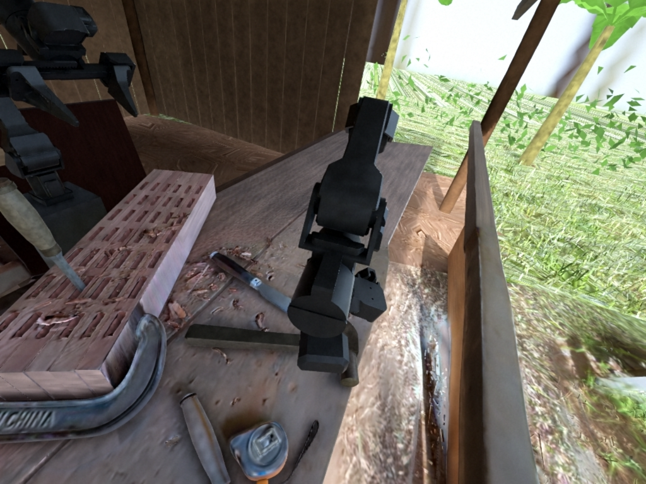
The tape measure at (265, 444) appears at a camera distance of 31.3 centimeters.
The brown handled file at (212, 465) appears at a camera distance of 30.3 centimeters.
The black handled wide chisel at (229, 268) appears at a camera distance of 55.1 centimeters.
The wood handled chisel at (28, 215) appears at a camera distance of 31.3 centimeters.
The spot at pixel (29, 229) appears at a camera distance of 31.9 centimeters.
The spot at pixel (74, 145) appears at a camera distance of 116.2 centimeters.
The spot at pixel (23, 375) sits 30.4 centimeters from the camera.
